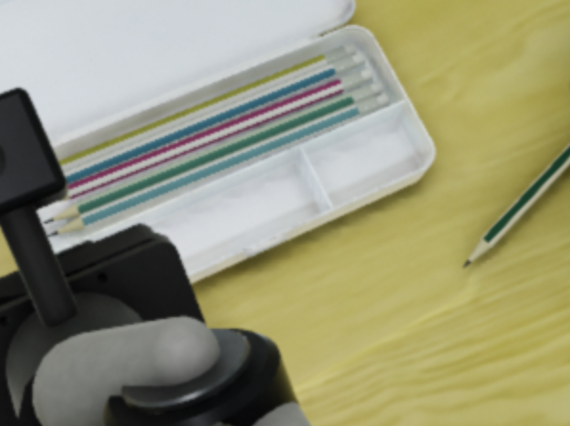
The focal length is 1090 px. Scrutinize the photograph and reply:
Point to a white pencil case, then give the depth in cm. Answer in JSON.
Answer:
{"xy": [259, 8], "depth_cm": 57.4}

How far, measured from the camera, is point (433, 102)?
0.59 m

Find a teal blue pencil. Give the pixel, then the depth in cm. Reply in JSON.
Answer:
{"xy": [291, 138], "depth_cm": 56.4}

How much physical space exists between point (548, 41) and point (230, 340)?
13.33 inches

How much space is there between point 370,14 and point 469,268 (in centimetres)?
15.3

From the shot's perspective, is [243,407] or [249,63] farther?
[249,63]

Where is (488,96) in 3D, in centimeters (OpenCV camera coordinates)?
(11.2, -6.4, 59.2)

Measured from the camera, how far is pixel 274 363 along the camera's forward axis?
334 mm

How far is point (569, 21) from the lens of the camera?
611mm

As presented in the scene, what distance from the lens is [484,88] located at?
59.3 cm

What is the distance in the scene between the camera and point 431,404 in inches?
21.24

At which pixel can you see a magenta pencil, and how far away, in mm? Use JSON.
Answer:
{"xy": [270, 113], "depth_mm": 568}

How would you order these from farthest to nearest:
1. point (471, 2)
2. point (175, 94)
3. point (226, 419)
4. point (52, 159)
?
point (471, 2), point (175, 94), point (52, 159), point (226, 419)

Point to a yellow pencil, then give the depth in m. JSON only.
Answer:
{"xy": [136, 134], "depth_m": 0.557}

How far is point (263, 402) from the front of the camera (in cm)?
32.4

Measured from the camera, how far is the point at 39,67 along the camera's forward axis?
0.55 meters

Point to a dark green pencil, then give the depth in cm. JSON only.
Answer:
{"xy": [555, 165], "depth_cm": 56.6}

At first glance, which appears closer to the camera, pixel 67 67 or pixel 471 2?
pixel 67 67

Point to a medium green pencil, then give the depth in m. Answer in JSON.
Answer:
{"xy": [312, 115], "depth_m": 0.570}

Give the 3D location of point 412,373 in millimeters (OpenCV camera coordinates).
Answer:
(63, 80, 543)

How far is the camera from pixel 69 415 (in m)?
0.36

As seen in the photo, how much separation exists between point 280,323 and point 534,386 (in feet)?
0.43

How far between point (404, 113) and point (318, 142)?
51mm
